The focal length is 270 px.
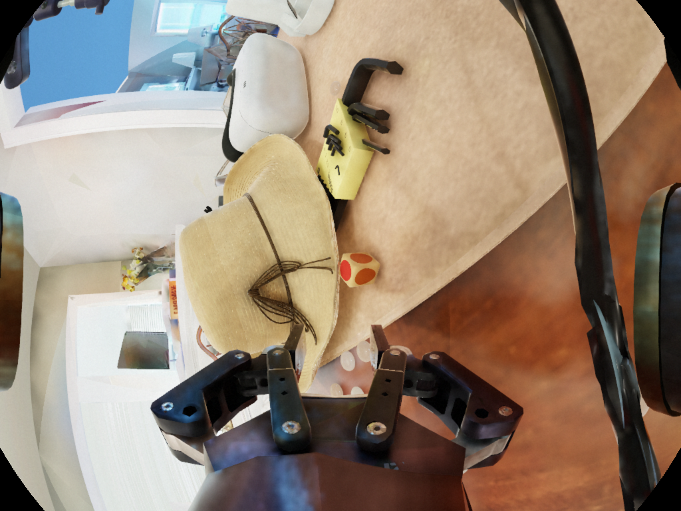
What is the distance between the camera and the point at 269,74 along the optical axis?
0.251 metres

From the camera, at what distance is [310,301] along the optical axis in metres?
0.264

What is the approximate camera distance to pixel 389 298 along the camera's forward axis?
200 millimetres

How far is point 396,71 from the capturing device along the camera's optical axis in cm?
15.7

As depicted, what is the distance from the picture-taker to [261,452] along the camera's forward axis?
0.206ft

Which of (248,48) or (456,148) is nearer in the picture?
(456,148)

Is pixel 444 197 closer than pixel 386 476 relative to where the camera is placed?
No

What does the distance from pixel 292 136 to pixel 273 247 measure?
5.74 inches

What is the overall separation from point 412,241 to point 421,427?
122 millimetres

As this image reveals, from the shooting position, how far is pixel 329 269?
0.228 metres

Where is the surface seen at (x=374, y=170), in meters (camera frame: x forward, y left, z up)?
(0.206, -0.027, 0.067)

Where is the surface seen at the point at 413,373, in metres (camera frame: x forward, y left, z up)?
(0.115, -0.034, -0.056)

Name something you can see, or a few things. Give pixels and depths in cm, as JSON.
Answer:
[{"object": "die", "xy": [365, 271], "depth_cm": 19.8}, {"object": "vr headset", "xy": [261, 69], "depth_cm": 24.6}]

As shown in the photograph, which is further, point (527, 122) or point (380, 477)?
point (527, 122)

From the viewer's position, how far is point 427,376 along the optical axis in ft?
0.371

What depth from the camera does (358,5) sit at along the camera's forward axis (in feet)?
0.640

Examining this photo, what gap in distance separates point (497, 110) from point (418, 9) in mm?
114

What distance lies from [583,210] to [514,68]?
0.114 m
